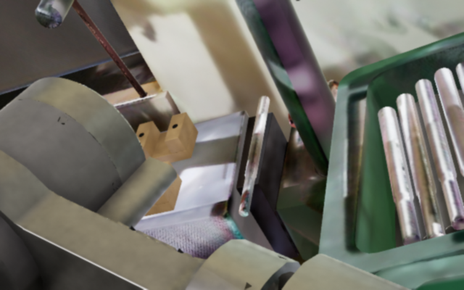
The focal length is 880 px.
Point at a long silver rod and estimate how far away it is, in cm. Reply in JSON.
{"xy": [259, 121], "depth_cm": 69.3}
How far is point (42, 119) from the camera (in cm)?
30.6
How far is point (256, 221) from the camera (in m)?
0.68
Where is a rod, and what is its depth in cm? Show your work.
Pixel: (419, 163)
Opposite edges: (410, 167), (429, 163)
Apparent span = √((429 - 410)² + (167 - 163)²) = 19 px
Physical span ≈ 1.2 cm
Depth = focal length · physical span / apparent span = 880 · 1.2 / 19 = 55.6 cm
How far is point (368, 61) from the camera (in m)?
0.70
